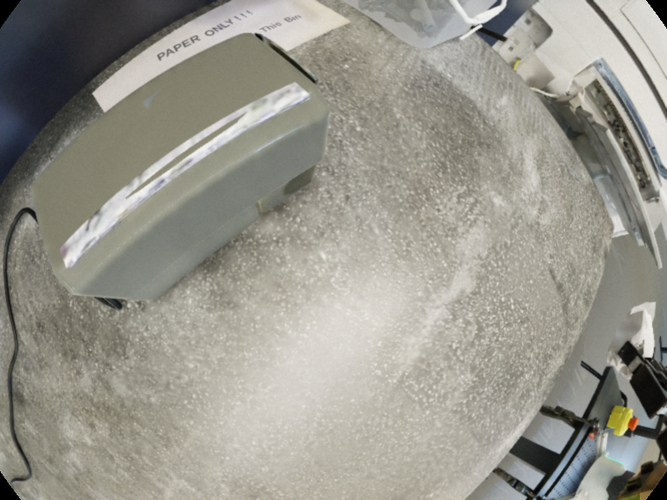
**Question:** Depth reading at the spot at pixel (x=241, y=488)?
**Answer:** about 162 millimetres

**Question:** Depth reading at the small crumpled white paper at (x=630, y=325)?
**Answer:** about 181 millimetres

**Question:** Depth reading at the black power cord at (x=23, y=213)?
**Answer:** about 142 millimetres

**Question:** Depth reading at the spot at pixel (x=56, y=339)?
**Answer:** about 147 millimetres

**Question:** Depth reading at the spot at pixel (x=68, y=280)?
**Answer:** about 82 millimetres

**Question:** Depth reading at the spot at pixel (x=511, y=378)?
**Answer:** about 219 millimetres

